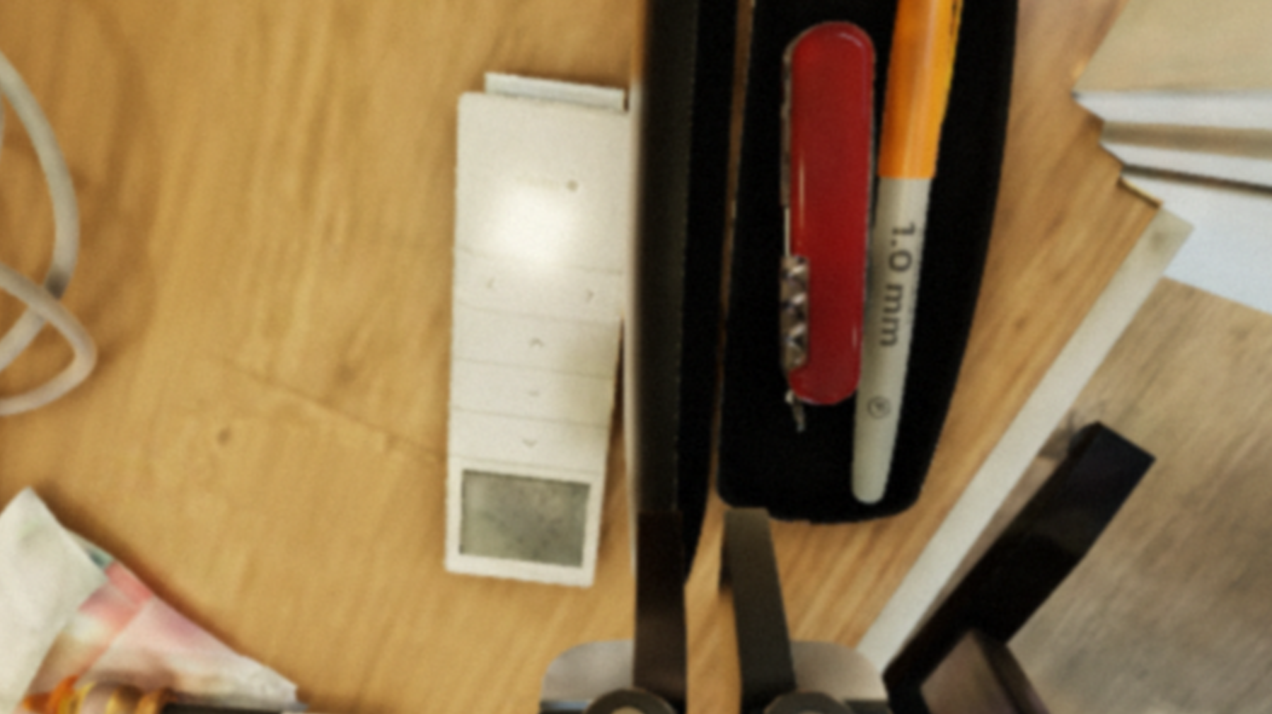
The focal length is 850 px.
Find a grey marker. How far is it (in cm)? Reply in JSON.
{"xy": [886, 369], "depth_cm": 22.0}
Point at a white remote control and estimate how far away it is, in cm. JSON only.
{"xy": [501, 417], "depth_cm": 22.6}
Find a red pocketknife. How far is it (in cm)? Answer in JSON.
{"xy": [828, 173], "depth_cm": 19.6}
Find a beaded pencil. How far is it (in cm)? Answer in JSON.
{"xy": [90, 710], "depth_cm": 26.1}
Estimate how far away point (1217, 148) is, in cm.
16.5
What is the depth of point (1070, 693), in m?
1.168
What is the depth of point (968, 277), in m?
0.218
